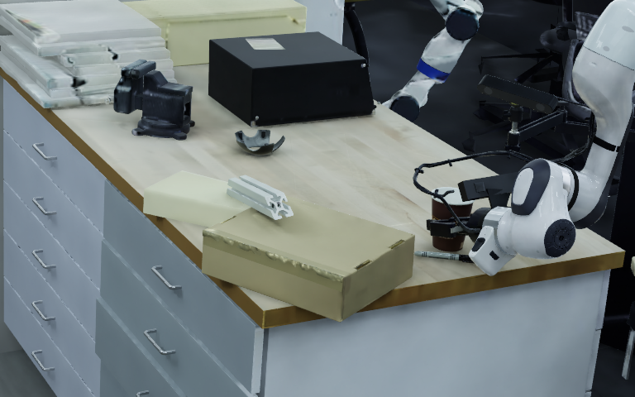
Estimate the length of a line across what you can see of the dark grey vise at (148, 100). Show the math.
Physical size ≈ 19.6 cm
Endpoints: (118, 81), (190, 127)
Size in pixels = √((190 - 118)² + (127 - 81)²) = 85 px
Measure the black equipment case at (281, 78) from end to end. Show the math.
Physical size ≈ 40.1 cm
Endpoints: (208, 84), (368, 73)
Size in pixels = √((368 - 208)² + (84 - 73)²) = 160 px
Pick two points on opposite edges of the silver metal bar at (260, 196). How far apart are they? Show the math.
Physical size ≈ 5.1 cm
Endpoints: (254, 208), (267, 185)
Size in pixels = √((267 - 254)² + (208 - 185)²) = 26 px
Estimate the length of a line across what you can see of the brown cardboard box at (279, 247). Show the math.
Physical size ≈ 36.2 cm
Endpoints: (210, 226), (399, 285)
Size in pixels = √((399 - 210)² + (285 - 226)²) = 198 px
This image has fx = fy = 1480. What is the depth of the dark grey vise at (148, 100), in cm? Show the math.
Depth = focal length × physical size / size in pixels = 1480 × 19.6 / 85 = 341.3 cm
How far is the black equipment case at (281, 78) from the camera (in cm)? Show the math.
Depth = focal length × physical size / size in pixels = 1480 × 40.1 / 160 = 370.9 cm
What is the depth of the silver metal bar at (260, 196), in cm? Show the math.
Depth = focal length × physical size / size in pixels = 1480 × 5.1 / 26 = 290.3 cm
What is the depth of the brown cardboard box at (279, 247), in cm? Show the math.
Depth = focal length × physical size / size in pixels = 1480 × 36.2 / 198 = 270.6 cm
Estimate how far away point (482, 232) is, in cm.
274.4
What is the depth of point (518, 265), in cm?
287.3
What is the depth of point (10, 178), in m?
3.929
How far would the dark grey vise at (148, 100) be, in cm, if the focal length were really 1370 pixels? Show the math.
Depth = focal length × physical size / size in pixels = 1370 × 19.6 / 85 = 315.9 cm
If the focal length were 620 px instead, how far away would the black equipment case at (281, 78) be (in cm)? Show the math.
Depth = focal length × physical size / size in pixels = 620 × 40.1 / 160 = 155.4 cm
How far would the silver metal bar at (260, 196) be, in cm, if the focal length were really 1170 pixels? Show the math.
Depth = focal length × physical size / size in pixels = 1170 × 5.1 / 26 = 229.5 cm
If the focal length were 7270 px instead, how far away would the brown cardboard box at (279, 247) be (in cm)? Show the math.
Depth = focal length × physical size / size in pixels = 7270 × 36.2 / 198 = 1329.2 cm
